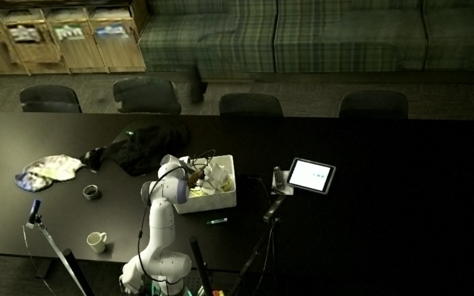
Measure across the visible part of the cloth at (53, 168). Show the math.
Real size ≈ 37.7 cm
Edge pixels: (23, 168), (80, 168)
Size in pixels = 80 - 23 = 57 px
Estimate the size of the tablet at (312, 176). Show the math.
Real size ≈ 26.7 cm
Edge pixels: (289, 170), (332, 181)
Size in pixels = √((332 - 289)² + (181 - 170)²) = 44 px
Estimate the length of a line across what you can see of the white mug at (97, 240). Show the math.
Real size ≈ 11.6 cm
Edge pixels: (97, 232), (97, 252)
Size in pixels = 252 - 232 = 20 px
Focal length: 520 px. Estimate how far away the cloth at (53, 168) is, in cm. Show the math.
Depth = focal length × real size / size in pixels = 520 × 37.7 / 57 = 343.9 cm
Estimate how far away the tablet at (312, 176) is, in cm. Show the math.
Depth = focal length × real size / size in pixels = 520 × 26.7 / 44 = 315.5 cm
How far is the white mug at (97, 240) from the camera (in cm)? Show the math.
Depth = focal length × real size / size in pixels = 520 × 11.6 / 20 = 301.6 cm
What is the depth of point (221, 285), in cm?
271.0
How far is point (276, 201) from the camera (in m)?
2.468
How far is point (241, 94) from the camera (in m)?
3.619
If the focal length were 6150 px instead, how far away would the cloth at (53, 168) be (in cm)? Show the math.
Depth = focal length × real size / size in pixels = 6150 × 37.7 / 57 = 4067.6 cm
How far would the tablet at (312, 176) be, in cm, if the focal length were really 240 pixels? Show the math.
Depth = focal length × real size / size in pixels = 240 × 26.7 / 44 = 145.6 cm
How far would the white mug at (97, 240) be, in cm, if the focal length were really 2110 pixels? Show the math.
Depth = focal length × real size / size in pixels = 2110 × 11.6 / 20 = 1223.8 cm
